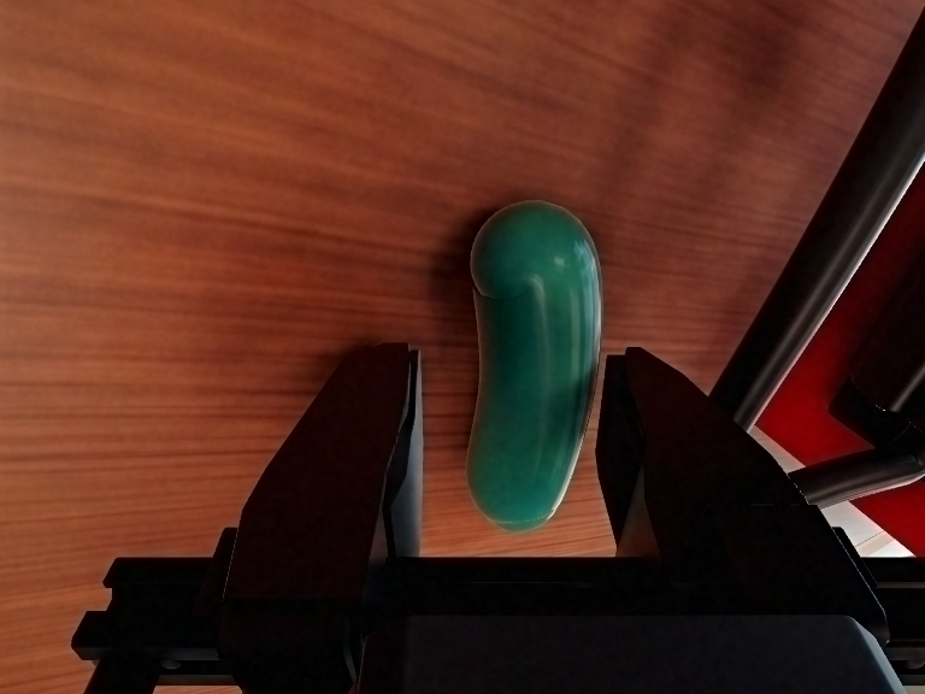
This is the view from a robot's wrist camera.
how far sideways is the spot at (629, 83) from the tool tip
0.7 inches right
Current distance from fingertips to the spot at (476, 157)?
roughly 1.6 inches
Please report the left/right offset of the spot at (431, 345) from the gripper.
0.6 inches left
